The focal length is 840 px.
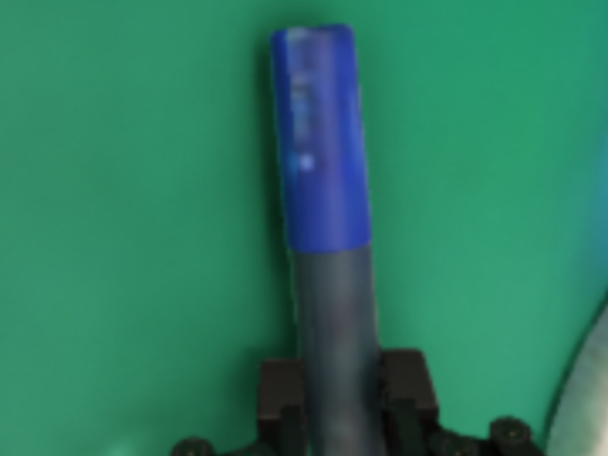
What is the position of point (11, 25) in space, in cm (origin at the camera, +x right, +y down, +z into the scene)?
(-5.2, -3.6, 14.7)

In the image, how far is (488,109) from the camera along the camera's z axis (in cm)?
19.1

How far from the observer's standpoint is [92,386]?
6.44 inches

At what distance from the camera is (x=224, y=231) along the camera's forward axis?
6.68 inches

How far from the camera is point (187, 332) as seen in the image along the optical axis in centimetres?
17.0

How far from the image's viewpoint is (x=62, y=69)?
5.98 inches

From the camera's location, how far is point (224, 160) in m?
0.167

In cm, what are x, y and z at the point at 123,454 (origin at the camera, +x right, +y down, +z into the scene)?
(-3.6, 4.5, 16.8)

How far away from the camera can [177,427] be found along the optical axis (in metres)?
0.172

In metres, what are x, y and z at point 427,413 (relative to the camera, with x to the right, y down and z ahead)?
(0.022, 0.033, 0.154)

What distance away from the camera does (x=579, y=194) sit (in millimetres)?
205

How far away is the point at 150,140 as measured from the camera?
0.161 m
